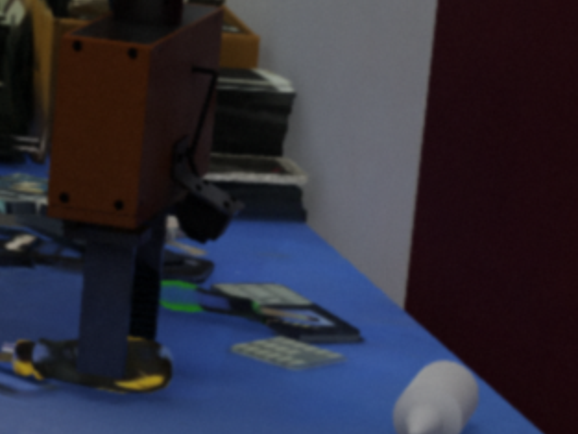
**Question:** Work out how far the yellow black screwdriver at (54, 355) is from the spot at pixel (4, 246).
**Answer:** 1.0 ft.

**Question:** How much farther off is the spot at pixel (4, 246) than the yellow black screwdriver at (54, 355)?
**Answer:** 0.9 ft.

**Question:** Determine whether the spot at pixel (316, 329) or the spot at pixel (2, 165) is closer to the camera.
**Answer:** The spot at pixel (316, 329).

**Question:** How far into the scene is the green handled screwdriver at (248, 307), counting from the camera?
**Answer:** 5.8 ft.

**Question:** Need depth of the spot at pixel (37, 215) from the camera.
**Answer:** 6.5 ft.

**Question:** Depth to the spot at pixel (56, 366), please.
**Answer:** 5.3 ft.

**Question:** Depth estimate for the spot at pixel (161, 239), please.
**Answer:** 5.3 ft.

